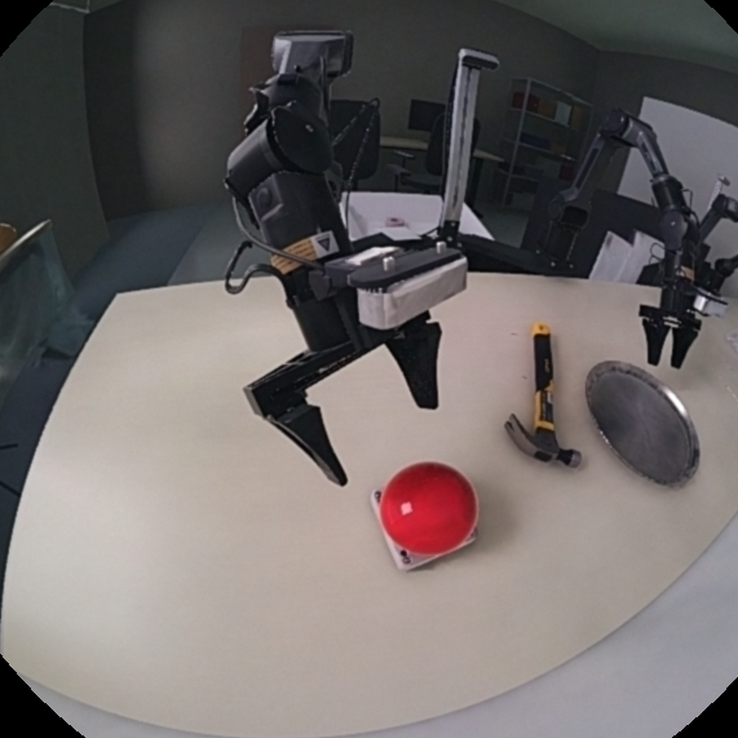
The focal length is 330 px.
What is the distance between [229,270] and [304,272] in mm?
58

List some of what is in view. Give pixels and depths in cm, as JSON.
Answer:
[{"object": "red button", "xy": [429, 524], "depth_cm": 24.2}, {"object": "hammer", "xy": [533, 447], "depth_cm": 35.7}, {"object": "silver metal plate", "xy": [624, 389], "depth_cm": 45.8}]

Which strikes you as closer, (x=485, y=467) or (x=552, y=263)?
(x=485, y=467)

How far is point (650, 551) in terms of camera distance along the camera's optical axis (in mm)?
262

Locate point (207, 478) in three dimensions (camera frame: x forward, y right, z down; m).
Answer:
(0.323, -0.178, 0.122)

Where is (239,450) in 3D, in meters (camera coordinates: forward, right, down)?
(0.353, -0.148, 0.094)

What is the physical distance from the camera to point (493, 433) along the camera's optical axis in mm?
393

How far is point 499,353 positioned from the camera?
0.504 metres

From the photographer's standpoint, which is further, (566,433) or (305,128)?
(566,433)

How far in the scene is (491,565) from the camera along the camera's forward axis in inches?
10.86

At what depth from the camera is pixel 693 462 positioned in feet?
1.113

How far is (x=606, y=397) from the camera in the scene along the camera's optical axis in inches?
17.47

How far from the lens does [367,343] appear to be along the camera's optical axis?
0.203m

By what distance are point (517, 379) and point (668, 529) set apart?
0.327 metres

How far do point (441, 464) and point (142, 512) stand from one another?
31.9 cm

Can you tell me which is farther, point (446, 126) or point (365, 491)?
point (446, 126)

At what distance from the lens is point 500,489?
338mm

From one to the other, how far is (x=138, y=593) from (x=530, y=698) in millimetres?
358
